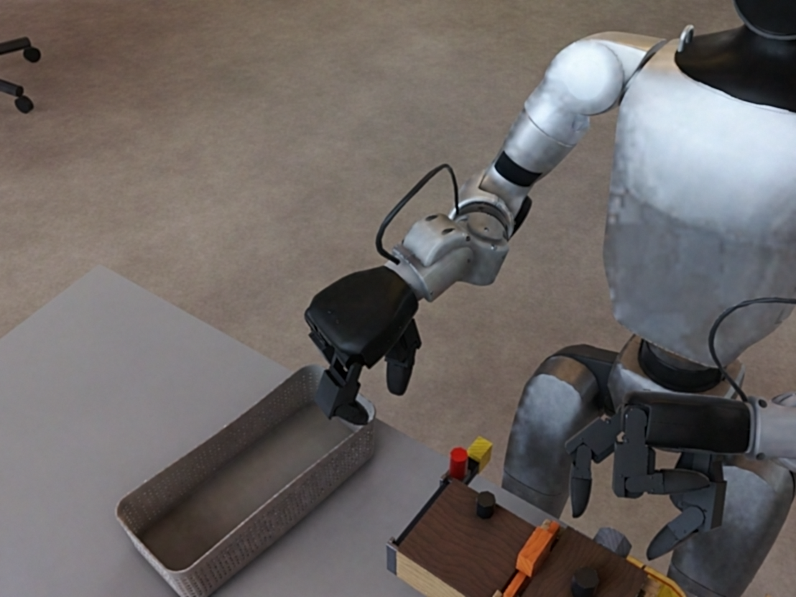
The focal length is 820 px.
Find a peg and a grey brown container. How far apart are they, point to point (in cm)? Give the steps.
Peg: pixel (461, 459), depth ≈ 66.9 cm
Grey brown container: pixel (283, 465), depth ≈ 81.5 cm
Offset across the image ≈ 17.0 cm
Depth offset = 81.5 - 66.9 = 14.6 cm
Total distance = √(offset across the image² + depth offset²) = √(17.0² + 14.6²) = 22.4 cm
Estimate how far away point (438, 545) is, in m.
0.631
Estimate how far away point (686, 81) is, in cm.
70.0
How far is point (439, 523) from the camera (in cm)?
64.4
